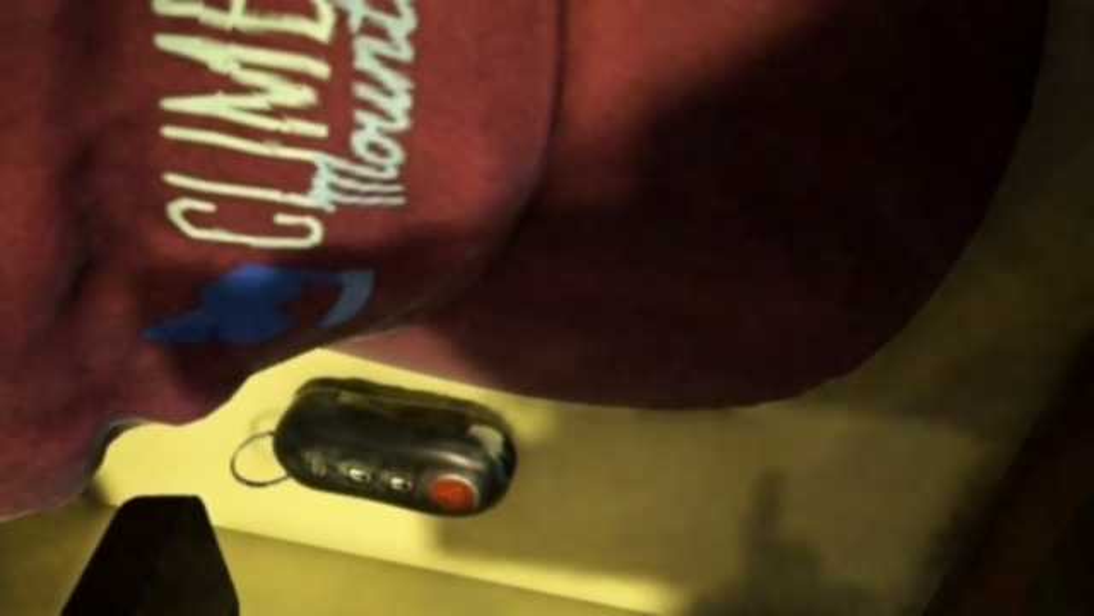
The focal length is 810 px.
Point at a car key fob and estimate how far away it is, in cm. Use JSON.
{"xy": [344, 433], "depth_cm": 21.0}
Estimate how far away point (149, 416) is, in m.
0.142
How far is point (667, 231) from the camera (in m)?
0.136
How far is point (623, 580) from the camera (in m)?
0.253
